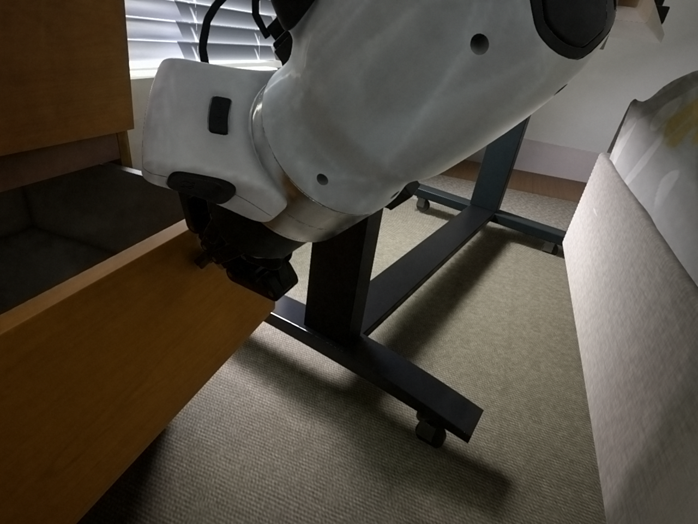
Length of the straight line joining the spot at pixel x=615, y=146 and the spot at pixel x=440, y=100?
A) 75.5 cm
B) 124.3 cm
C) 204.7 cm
B
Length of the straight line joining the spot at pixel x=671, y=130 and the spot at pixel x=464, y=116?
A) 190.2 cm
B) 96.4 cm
B
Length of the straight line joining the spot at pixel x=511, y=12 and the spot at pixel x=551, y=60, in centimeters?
2.1 cm.
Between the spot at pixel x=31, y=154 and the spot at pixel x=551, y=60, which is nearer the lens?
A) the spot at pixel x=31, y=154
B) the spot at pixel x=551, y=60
B
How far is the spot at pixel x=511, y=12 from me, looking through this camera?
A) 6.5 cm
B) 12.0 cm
B
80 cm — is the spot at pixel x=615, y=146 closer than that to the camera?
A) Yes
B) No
B
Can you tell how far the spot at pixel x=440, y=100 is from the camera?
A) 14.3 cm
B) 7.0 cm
A
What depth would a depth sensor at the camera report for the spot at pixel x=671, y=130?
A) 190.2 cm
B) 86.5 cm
B
